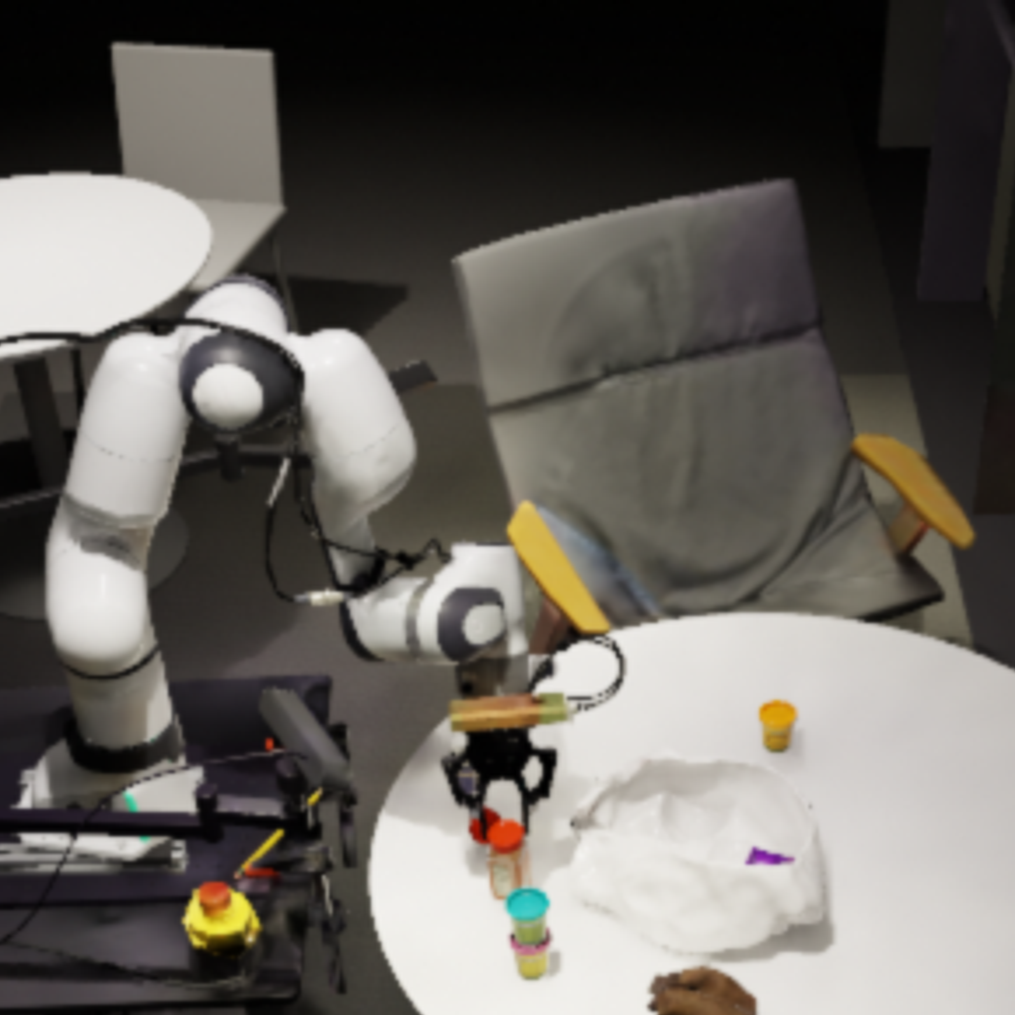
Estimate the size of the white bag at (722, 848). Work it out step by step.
True size ≈ 29.4 cm
Opposite edges: (578, 848), (822, 848)
Apparent size = 822 - 578 = 244 px
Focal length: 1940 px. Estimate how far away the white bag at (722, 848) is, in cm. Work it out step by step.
Depth = focal length × true size / apparent size = 1940 × 29.4 / 244 = 233.8 cm
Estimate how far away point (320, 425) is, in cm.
200.2
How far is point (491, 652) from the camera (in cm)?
224.2
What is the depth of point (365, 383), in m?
1.99
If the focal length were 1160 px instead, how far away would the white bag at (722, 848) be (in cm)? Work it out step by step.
Depth = focal length × true size / apparent size = 1160 × 29.4 / 244 = 139.8 cm
